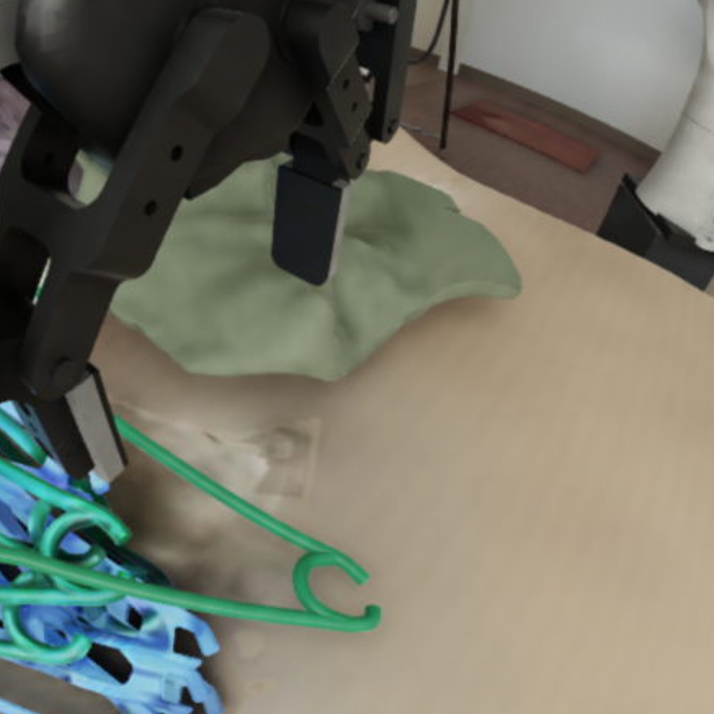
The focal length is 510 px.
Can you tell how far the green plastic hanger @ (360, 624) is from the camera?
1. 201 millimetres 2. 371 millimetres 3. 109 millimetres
1. 201 millimetres
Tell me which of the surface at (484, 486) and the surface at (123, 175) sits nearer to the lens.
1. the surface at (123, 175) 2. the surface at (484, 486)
1. the surface at (123, 175)
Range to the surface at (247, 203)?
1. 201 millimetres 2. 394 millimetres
2. 394 millimetres
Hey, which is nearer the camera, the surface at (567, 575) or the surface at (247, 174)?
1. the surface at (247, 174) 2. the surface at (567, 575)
2. the surface at (567, 575)
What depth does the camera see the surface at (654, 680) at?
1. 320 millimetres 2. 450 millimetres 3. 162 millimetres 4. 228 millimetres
4. 228 millimetres
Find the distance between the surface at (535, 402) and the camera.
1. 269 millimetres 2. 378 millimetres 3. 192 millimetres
2. 378 millimetres
